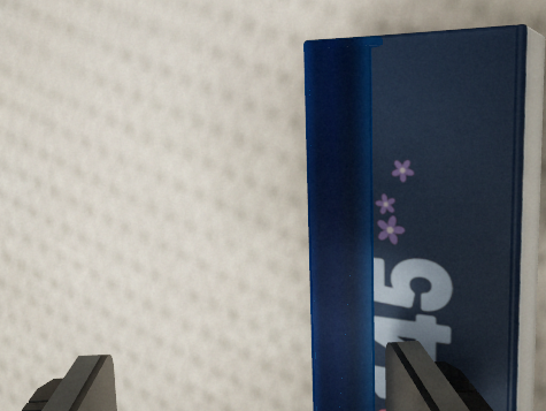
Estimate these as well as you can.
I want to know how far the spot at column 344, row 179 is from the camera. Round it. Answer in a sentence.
From the viewpoint of this photo, the spot at column 344, row 179 is 16cm away.
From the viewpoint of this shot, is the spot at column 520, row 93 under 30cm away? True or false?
True
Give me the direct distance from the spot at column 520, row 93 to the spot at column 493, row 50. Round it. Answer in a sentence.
The spot at column 520, row 93 and the spot at column 493, row 50 sit about 1cm from each other.
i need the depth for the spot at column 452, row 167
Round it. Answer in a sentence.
The camera is separated from the spot at column 452, row 167 by 14cm.
